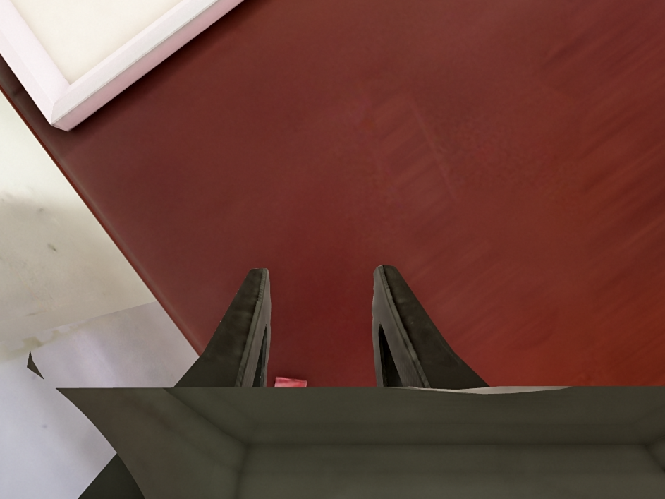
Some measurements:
point (x=615, y=1) offset from gripper (L/R) = 13.2 cm right
lateral correction for point (x=647, y=202) = 14.6 cm right
remaining TCP advance to point (x=647, y=202) = 6.4 cm
point (x=32, y=433) horizontal offset from tool tip = 25.9 cm left
gripper advance to level with point (x=32, y=433) = 6.0 cm
